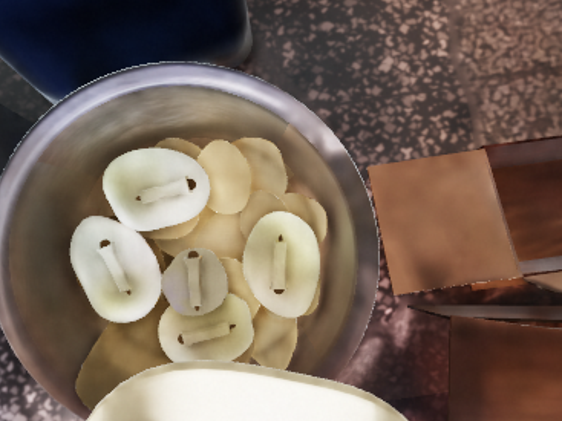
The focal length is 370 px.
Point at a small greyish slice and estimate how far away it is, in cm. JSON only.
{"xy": [199, 277], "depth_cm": 30.0}
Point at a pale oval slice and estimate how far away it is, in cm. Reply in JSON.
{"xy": [141, 187], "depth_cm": 29.6}
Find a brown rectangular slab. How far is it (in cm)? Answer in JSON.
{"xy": [454, 230], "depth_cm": 42.8}
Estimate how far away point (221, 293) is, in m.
0.304
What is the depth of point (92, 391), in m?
0.268
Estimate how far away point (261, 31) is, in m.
0.595
